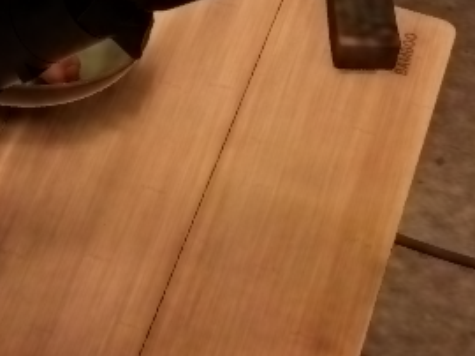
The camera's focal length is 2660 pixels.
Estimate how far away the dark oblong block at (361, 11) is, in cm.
213.6
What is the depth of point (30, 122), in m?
1.98
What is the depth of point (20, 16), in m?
1.67
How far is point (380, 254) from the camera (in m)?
1.91
